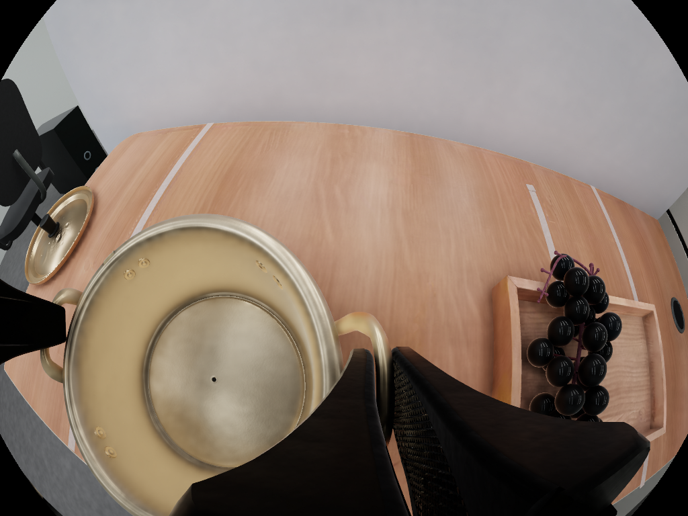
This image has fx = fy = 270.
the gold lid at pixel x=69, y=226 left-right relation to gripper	Left.
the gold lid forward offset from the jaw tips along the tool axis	151 millimeters.
